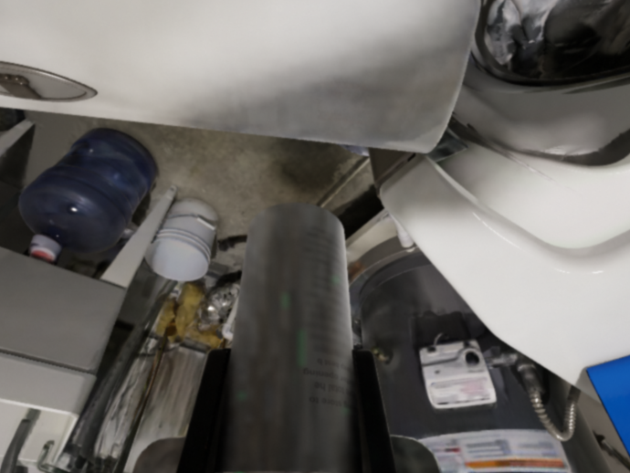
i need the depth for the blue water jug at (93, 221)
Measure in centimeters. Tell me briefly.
I'd estimate 92.4 cm.
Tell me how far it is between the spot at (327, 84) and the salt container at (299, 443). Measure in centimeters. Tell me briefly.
approx 18.2 cm
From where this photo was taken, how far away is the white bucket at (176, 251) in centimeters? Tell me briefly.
It's about 140.4 cm away.
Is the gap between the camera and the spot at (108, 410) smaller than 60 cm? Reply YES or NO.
NO
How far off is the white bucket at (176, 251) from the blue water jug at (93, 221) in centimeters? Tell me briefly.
It's about 49.3 cm.
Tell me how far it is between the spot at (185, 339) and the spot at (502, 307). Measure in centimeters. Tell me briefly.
Close to 138.8 cm.
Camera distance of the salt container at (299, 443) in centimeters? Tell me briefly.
Estimated at 7.9 cm.
